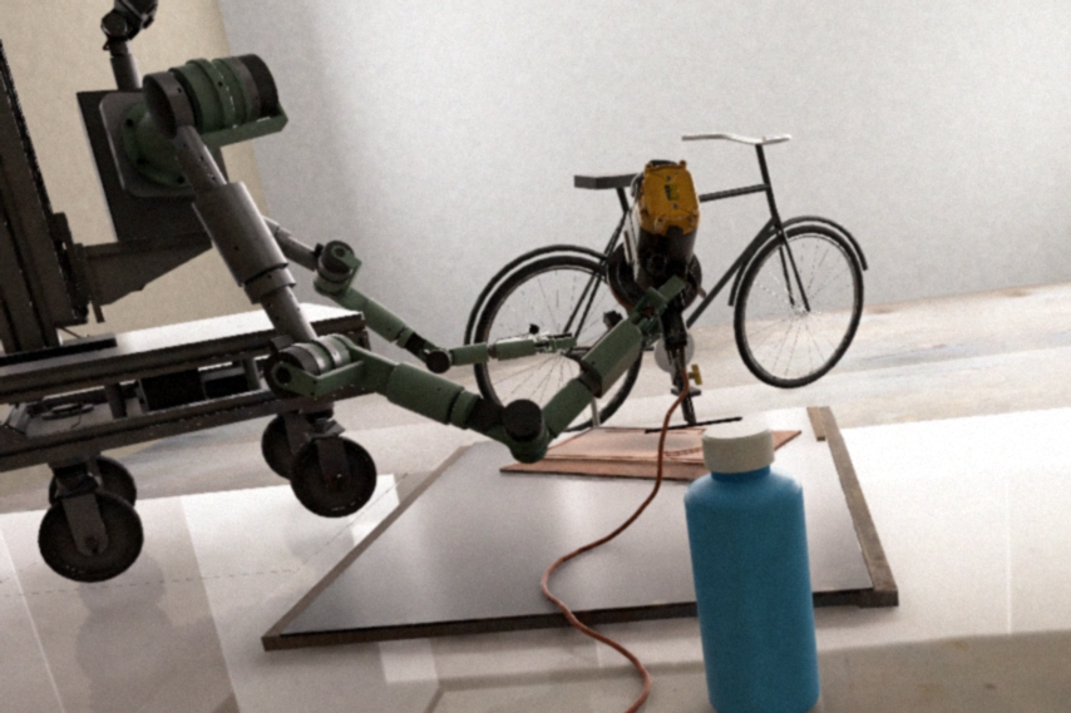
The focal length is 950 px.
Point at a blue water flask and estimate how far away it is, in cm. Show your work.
Pixel: (765, 556)
Edges: (697, 604), (811, 591)
Apparent size = √((811 - 697)² + (604 - 591)²) = 115 px
Physical size ≈ 10.9 cm
Distance = focal length × physical size / apparent size = 950 × 10.9 / 115 = 90.0 cm
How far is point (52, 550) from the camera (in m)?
1.495
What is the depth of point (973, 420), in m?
1.871
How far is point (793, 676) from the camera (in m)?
0.896
